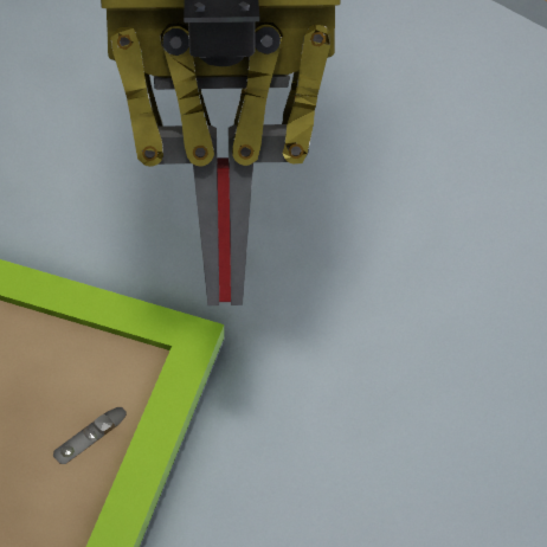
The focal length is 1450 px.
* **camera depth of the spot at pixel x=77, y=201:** 72.1 cm
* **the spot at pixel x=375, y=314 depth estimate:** 68.9 cm
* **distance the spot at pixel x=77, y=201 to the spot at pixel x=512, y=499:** 25.6 cm
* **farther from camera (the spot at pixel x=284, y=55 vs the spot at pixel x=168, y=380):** The spot at pixel x=168, y=380
